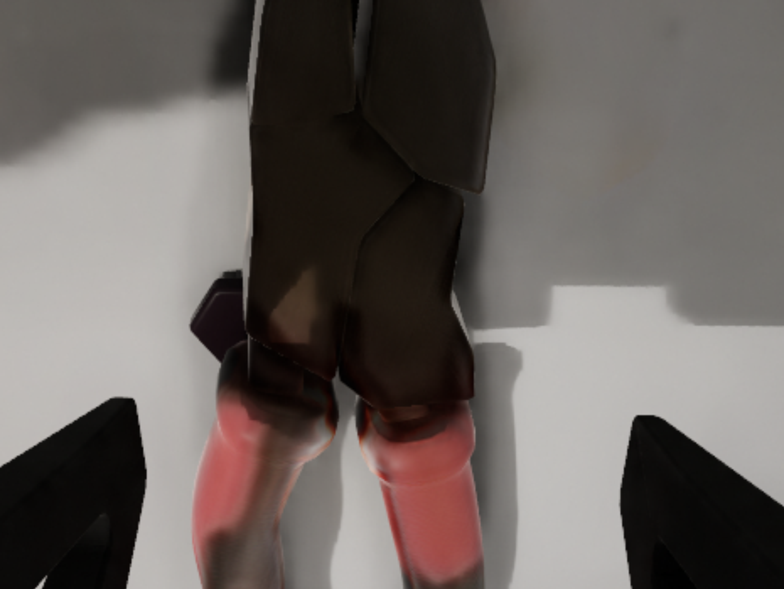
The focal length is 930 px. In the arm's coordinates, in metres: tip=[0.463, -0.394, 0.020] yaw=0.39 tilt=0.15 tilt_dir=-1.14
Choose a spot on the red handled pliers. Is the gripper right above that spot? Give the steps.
Red handled pliers: pixel (376, 306)
Where the gripper would land: (380, 350)
Gap right in the picture ≈ 0.000 m
Gap up in the picture ≈ 0.009 m
Picture right, in the arm's axes = (cos(yaw), sin(yaw)) = (cos(0.39), sin(0.39)) = (0.925, 0.380)
Picture up, in the arm's axes = (-sin(yaw), cos(yaw)) = (-0.380, 0.925)
Move = gap right * picture right + gap up * picture up = 0.000 * (0.925, 0.380) + 0.009 * (-0.380, 0.925) = (-0.003, 0.008) m
Target = tip + move = (0.463, -0.394) + (-0.003, 0.008) = (0.460, -0.386) m
Distance to move = sqrt((-0.003)^2 + 0.008^2) = 0.009 m
Lined up (within 0.02 m)? 0.009 < 0.02, so yes
